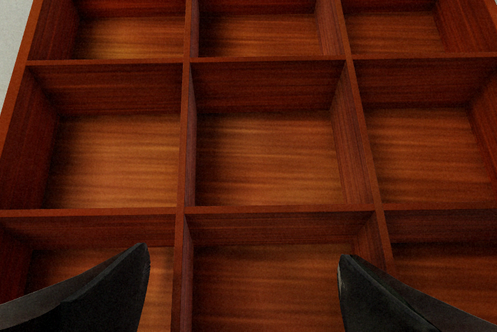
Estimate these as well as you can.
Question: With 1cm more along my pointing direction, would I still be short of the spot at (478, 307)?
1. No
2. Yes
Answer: 2

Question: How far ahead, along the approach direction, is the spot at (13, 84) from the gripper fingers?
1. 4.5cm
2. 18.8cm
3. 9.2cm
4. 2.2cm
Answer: 3

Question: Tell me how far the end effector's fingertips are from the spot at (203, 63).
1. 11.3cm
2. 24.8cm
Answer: 1

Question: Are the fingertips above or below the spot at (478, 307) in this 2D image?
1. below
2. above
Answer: 2

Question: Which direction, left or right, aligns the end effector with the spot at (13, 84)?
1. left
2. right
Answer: 1

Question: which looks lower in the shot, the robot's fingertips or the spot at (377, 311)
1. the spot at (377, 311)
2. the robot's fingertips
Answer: 1

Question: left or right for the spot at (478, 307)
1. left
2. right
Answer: 2

